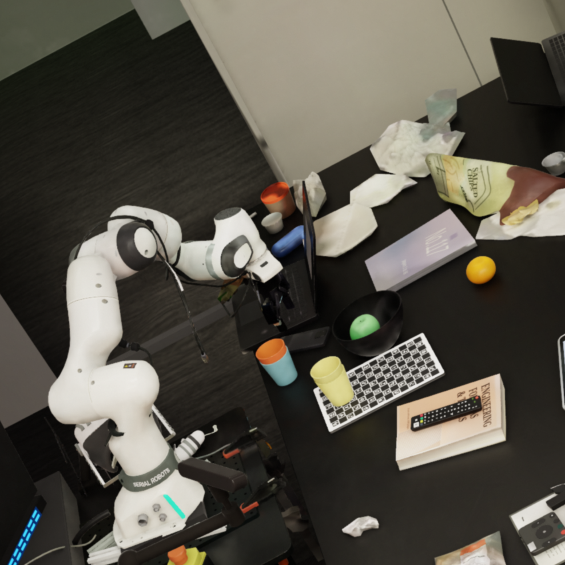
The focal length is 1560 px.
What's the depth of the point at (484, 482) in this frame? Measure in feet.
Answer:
10.6 ft from the camera.
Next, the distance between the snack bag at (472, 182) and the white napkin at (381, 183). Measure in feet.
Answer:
I'd say 1.4 ft.
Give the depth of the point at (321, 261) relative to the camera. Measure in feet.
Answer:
The point at (321, 261) sits about 14.1 ft away.
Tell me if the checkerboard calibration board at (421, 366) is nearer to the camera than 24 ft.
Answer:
yes
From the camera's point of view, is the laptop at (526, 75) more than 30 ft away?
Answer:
no
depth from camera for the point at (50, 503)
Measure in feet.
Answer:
The point at (50, 503) sits about 11.8 ft away.
